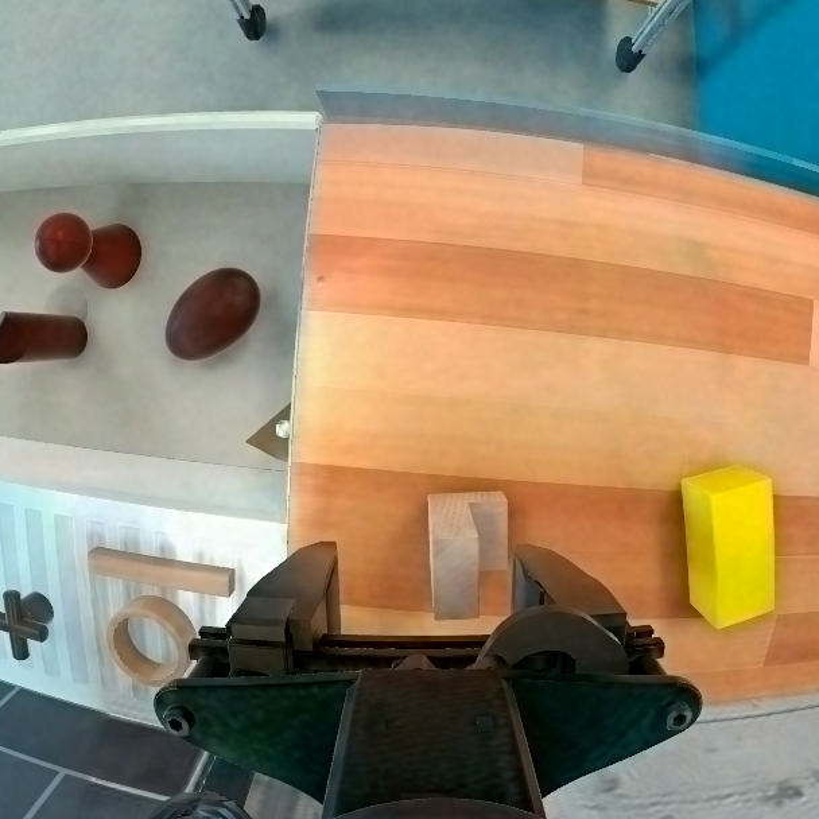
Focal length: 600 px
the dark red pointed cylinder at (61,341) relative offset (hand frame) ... Left by 20.0 centimeters; up by 7.3 centimeters; forward by 13.7 centimeters.
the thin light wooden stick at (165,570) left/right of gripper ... Left.
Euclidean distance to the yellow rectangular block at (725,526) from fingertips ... 12.5 centimeters.
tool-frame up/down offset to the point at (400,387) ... Up by 5.0 centimeters.
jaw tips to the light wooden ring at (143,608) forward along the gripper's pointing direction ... 6.1 centimeters.
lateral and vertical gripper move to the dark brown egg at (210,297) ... Left by 10.5 centimeters; up by 9.2 centimeters.
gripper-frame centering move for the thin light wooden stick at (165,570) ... Left by 10.8 centimeters; down by 2.5 centimeters.
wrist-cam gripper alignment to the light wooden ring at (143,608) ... Left by 11.9 centimeters; down by 4.1 centimeters.
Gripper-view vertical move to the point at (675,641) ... Down.
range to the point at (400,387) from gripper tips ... 9.2 centimeters.
